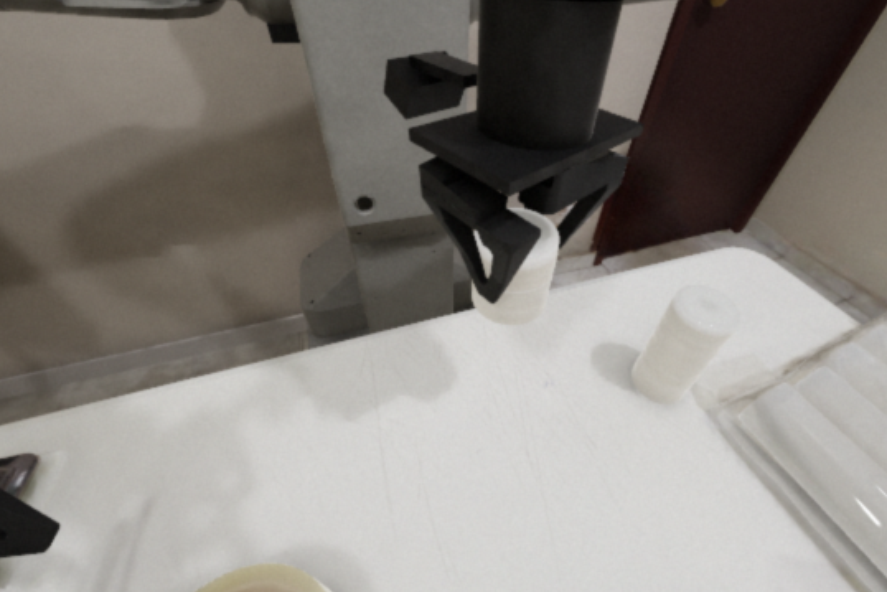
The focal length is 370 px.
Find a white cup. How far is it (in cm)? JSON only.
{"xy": [518, 314], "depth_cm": 24.1}
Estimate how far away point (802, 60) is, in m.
1.390
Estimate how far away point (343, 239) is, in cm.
99.8
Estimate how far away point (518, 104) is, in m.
0.152
